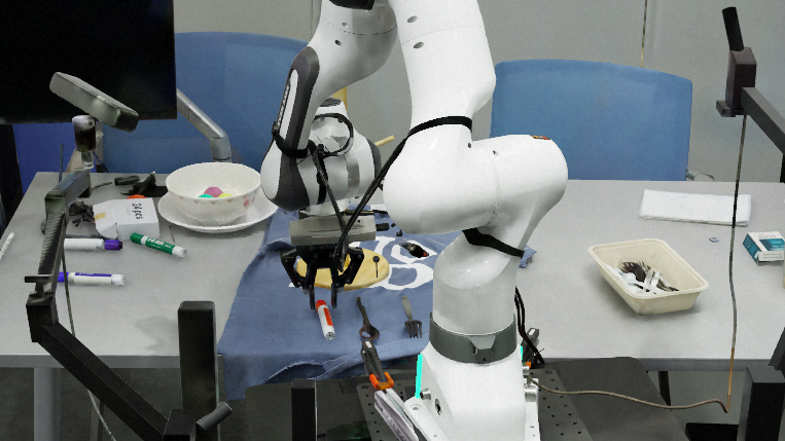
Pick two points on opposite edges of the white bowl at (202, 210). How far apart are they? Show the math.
Real size ≈ 16.3 cm
Opposite edges: (168, 193), (258, 193)
Size in the image = 258 - 168 = 90 px
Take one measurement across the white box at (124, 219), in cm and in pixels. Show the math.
Real size ≈ 11.2 cm
Opposite edges: (95, 221), (157, 217)
Size in the image = √((157 - 95)² + (221 - 217)²) = 62 px
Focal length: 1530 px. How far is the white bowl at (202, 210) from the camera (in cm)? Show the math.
Depth = focal length × real size / size in the image = 1530 × 16.3 / 90 = 277.1 cm
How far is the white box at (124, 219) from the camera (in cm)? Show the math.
Depth = focal length × real size / size in the image = 1530 × 11.2 / 62 = 276.4 cm
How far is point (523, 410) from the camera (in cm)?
204.2
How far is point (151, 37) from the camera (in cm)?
282.3
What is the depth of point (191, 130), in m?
3.483
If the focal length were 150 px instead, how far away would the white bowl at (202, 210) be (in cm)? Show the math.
Depth = focal length × real size / size in the image = 150 × 16.3 / 90 = 27.2 cm
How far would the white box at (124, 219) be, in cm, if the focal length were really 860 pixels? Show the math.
Depth = focal length × real size / size in the image = 860 × 11.2 / 62 = 155.4 cm
